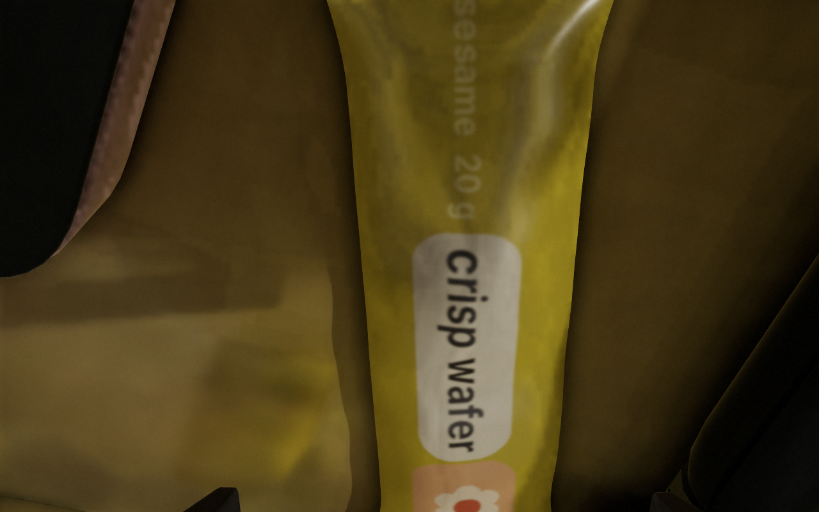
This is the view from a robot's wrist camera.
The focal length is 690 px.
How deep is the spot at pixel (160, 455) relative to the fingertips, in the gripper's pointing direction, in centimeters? Roughly 6.8 centimeters
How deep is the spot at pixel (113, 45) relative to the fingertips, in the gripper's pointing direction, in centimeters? Roughly 2.0 centimeters
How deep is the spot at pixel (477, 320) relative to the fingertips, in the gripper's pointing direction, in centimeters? Roughly 4.0 centimeters
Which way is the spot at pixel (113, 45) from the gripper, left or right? Left
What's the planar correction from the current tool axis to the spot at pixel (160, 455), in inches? Left by 2.9 inches, down by 1.5 inches
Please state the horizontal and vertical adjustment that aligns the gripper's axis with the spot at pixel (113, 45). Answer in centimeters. Left by 5.0 centimeters, up by 7.0 centimeters
